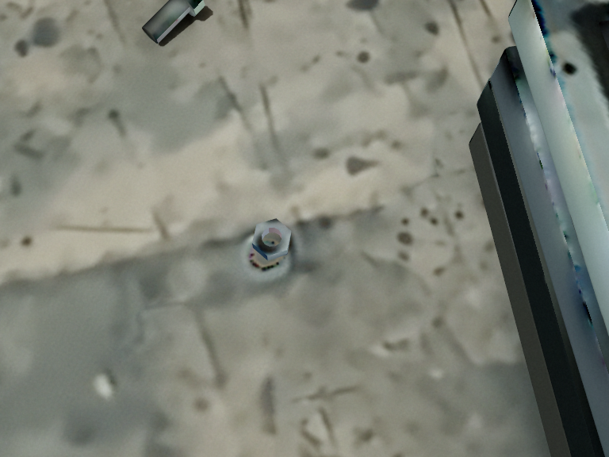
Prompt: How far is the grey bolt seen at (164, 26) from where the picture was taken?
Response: Approximately 330 millimetres.

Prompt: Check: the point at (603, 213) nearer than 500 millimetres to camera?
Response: Yep.

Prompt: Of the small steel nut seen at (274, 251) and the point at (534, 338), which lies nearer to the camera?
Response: Looks like the point at (534, 338).

